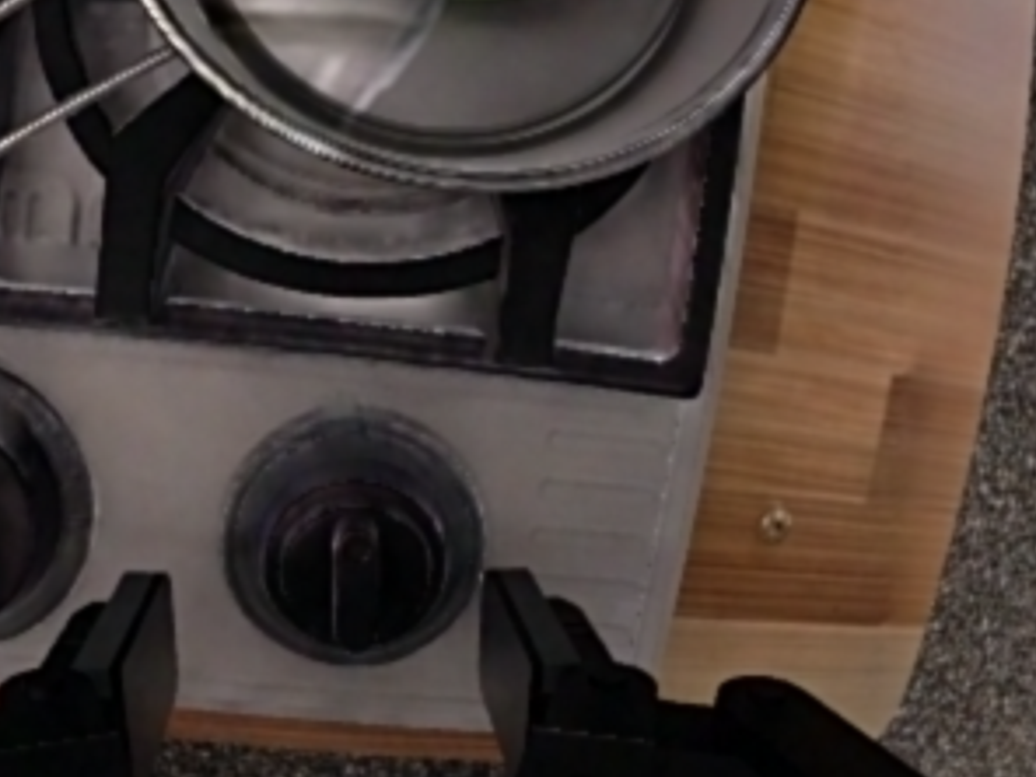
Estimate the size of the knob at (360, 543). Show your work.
Actual size ≈ 3.5 cm
Edges: (285, 619), (421, 483)
Apparent size = √((421 - 285)² + (619 - 483)²) = 192 px
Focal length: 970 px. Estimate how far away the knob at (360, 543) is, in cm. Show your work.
Depth = focal length · actual size / apparent size = 970 · 3.5 / 192 = 17.7 cm
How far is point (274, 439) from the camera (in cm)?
17.5
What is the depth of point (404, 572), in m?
0.168
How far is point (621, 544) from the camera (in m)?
0.186
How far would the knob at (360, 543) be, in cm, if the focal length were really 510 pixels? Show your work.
Depth = focal length · actual size / apparent size = 510 · 3.5 / 192 = 9.3 cm
